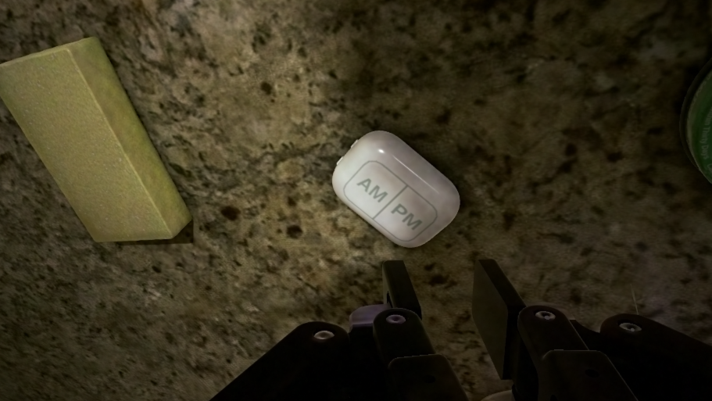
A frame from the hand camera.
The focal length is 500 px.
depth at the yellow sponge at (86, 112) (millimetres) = 265
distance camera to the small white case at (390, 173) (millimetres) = 229
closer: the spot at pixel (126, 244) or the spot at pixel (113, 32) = spot at pixel (113, 32)
